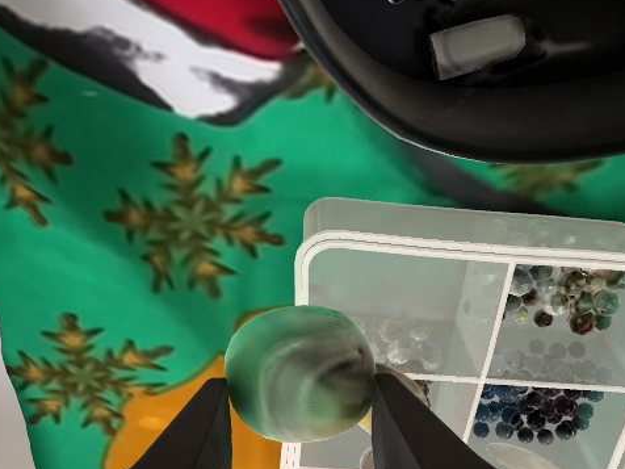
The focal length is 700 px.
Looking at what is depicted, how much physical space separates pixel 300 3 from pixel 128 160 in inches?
2.61

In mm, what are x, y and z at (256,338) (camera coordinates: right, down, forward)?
(-9, 16, 108)

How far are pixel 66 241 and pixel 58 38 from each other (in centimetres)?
5.3

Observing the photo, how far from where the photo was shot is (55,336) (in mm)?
192

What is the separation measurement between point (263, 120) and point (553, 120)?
0.211 feet

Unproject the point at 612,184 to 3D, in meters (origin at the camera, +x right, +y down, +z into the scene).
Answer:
(0.075, -0.012, 0.181)

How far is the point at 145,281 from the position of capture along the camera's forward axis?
0.186 m

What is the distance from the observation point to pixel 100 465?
218 millimetres

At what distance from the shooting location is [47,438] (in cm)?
21.2

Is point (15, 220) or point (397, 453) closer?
point (397, 453)

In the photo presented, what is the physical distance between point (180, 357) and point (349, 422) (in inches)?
3.78

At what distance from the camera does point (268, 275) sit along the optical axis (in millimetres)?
190

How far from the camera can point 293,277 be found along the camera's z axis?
0.624 feet

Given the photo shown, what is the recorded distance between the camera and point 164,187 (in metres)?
0.174

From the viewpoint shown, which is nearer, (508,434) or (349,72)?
(349,72)

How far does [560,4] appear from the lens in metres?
0.156

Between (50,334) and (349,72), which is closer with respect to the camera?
(349,72)
